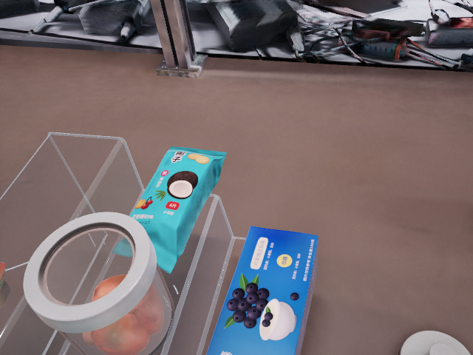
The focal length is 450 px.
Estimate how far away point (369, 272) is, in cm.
44.5
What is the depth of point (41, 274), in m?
0.279
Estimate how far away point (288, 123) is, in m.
0.621
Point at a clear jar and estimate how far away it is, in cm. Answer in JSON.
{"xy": [148, 323], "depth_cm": 28.7}
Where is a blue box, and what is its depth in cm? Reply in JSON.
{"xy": [273, 268], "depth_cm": 36.1}
